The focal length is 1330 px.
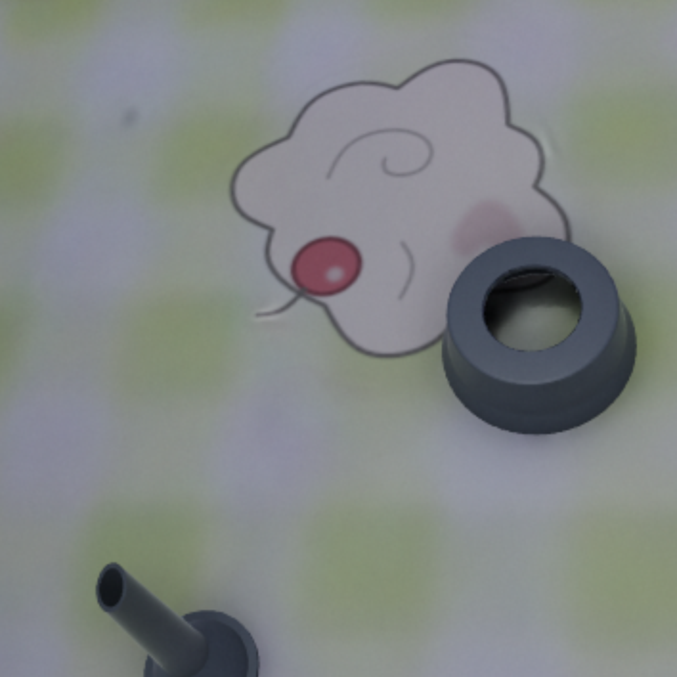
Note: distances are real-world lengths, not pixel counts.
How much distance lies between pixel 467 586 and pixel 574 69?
11.4 cm

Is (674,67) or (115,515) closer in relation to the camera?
(115,515)

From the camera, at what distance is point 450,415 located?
24.6 cm

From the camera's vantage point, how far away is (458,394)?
0.808 feet

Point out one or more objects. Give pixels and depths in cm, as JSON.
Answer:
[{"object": "grey coupler ring", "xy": [523, 402], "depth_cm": 23.4}]

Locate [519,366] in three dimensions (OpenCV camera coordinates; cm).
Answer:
(3.1, 0.5, 23.1)

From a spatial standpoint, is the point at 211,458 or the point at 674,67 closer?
the point at 211,458

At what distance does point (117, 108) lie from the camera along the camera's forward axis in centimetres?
29.9

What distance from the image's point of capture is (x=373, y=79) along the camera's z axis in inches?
11.35

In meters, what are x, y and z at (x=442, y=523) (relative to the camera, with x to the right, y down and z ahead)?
(0.019, 0.033, 0.237)

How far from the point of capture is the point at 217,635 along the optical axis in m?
0.227

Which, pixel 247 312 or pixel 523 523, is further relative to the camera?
pixel 247 312

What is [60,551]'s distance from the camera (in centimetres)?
25.0

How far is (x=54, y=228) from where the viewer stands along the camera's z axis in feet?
0.940

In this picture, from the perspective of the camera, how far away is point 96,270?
279mm

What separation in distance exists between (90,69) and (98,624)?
0.433 ft

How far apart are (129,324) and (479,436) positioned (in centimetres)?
7.6

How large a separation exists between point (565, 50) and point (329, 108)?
0.169 ft
